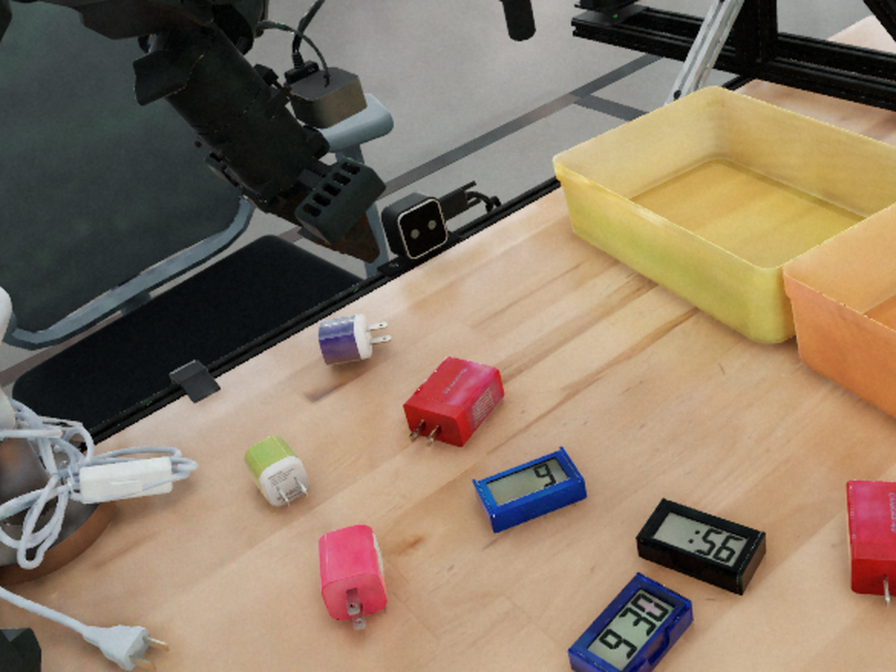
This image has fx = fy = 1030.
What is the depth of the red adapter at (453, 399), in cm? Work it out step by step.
True size ≈ 6.3 cm
Edge pixels: (424, 435), (483, 364)
Size in pixels = sqrt((483 - 424)^2 + (435 - 364)^2) = 92 px
Distance = focal length * true size / size in pixels = 1030 * 6.3 / 92 = 70.5 cm
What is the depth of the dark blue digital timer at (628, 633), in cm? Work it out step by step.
True size ≈ 3.7 cm
Edge pixels: (602, 611), (661, 660)
Size in pixels = sqrt((661 - 602)^2 + (660 - 611)^2) = 77 px
Distance = focal length * true size / size in pixels = 1030 * 3.7 / 77 = 49.5 cm
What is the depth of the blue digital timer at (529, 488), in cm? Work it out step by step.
True size ≈ 6.3 cm
Edge pixels: (481, 507), (578, 470)
Size in pixels = sqrt((578 - 481)^2 + (507 - 470)^2) = 104 px
Distance = focal length * true size / size in pixels = 1030 * 6.3 / 104 = 62.4 cm
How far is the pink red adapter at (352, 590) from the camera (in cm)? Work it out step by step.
True size ≈ 5.7 cm
Edge pixels: (345, 528), (358, 630)
Size in pixels = sqrt((358 - 345)^2 + (630 - 528)^2) = 103 px
Distance = focal length * true size / size in pixels = 1030 * 5.7 / 103 = 57.0 cm
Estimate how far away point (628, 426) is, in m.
0.66
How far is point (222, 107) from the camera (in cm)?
65.3
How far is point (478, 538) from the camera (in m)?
0.61
